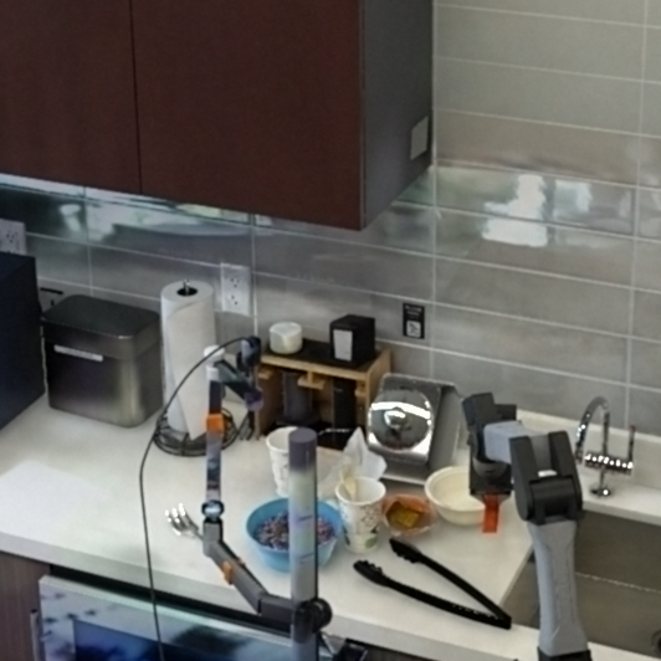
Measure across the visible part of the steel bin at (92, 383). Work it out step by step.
Actual size ≈ 24.9 cm
Opposite edges: (45, 383), (164, 383)
Size in pixels = 164 − 45 = 119 px
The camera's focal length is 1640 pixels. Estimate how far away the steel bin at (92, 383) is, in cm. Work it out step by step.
Depth = focal length × actual size ÷ size in pixels = 1640 × 24.9 ÷ 119 = 343.2 cm
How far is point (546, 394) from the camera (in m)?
3.231
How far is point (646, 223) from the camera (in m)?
3.040
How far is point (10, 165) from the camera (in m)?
3.108
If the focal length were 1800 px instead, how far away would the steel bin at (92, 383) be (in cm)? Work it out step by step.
Depth = focal length × actual size ÷ size in pixels = 1800 × 24.9 ÷ 119 = 376.6 cm
